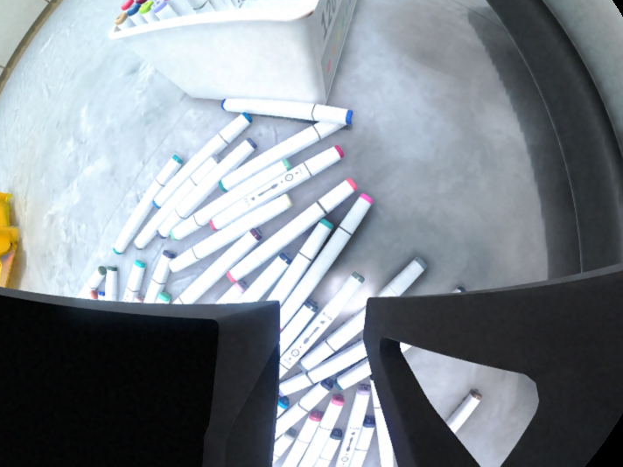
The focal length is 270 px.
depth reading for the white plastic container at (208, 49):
19 centimetres.
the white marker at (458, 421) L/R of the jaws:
Right.
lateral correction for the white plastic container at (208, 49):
Left.
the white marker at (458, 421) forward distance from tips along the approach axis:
9 centimetres.
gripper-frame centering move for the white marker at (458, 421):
17 centimetres to the right, 19 centimetres down.
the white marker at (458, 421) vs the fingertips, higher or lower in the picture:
Lower.
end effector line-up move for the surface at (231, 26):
5 centimetres to the left, 16 centimetres up.
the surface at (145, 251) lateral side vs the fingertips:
Left.
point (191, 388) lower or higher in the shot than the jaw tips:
Lower.
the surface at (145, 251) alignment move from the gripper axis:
19 centimetres to the left, 3 centimetres down.
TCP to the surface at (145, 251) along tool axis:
23 centimetres.
